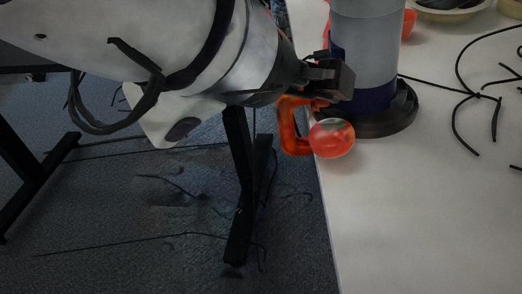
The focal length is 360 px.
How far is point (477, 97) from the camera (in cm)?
53.7
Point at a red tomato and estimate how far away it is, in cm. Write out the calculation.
Position in the image: (338, 140)
Endpoints: (308, 138), (354, 138)
Size in the image = 354 - 308 = 46 px
Physical size: about 5.9 cm
Distance = focal length * physical size / size in the image = 360 * 5.9 / 46 = 46.2 cm
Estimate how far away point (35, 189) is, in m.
1.499
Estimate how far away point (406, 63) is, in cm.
63.2
